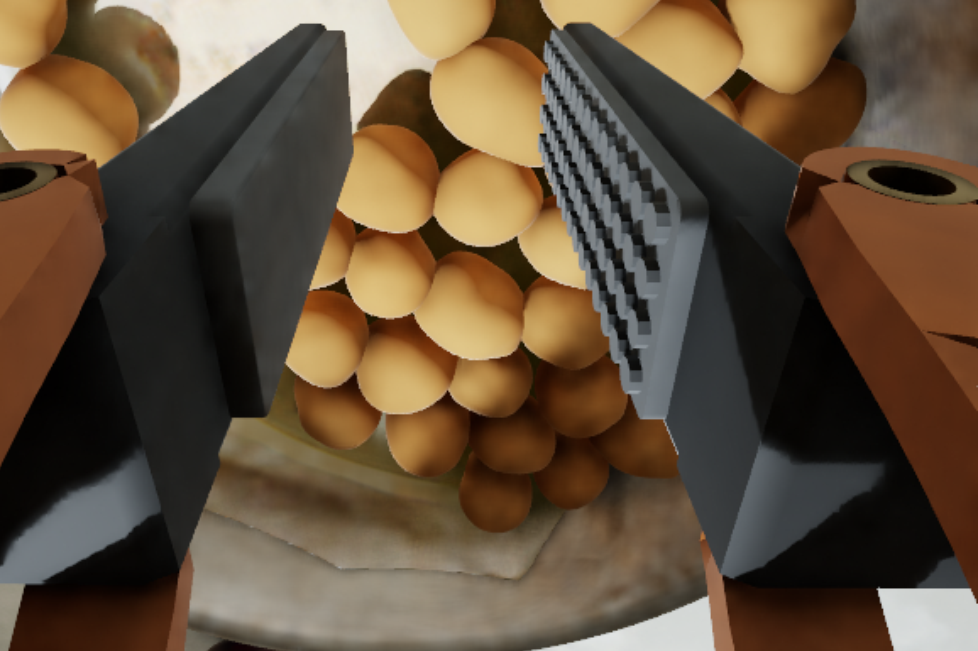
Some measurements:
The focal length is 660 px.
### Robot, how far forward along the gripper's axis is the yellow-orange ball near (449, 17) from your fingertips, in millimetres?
~44 millimetres

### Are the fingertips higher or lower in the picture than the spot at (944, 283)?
Higher

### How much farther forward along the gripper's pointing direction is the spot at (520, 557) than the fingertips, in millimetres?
~43 millimetres

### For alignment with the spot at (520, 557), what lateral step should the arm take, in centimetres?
2.7 centimetres to the right

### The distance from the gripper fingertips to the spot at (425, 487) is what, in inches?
~7.1 inches

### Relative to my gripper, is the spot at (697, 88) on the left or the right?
Right

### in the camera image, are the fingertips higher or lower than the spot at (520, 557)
Higher

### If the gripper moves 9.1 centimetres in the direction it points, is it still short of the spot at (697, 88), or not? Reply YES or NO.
NO

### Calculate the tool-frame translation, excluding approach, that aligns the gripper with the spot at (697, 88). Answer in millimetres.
56 millimetres to the right, then 11 millimetres down

